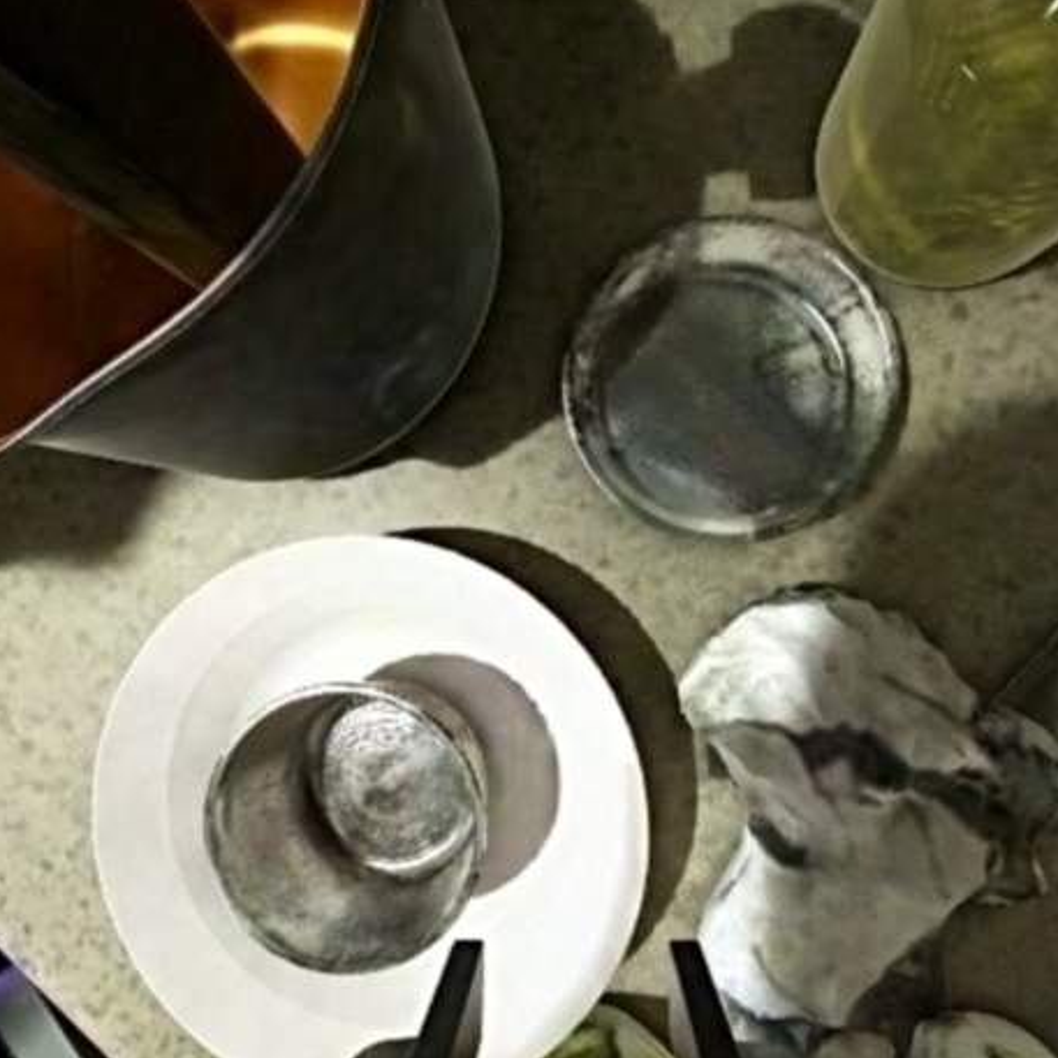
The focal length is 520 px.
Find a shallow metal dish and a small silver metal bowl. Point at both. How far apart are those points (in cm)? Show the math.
Shallow metal dish: pixel (723, 322), depth: about 23.0 cm
Small silver metal bowl: pixel (332, 836), depth: about 24.3 cm
Offset in the image plane: about 29.5 cm
Depth offset = 24.3 - 23.0 = 1.3 cm
Total distance = sqrt(offset in the image plane^2 + depth offset^2) = sqrt(29.5^2 + 1.3^2) = 29.5 cm
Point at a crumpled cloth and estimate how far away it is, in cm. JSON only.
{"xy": [818, 904], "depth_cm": 17.6}
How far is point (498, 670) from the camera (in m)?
0.24
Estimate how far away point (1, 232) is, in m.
0.23
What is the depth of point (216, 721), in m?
0.24
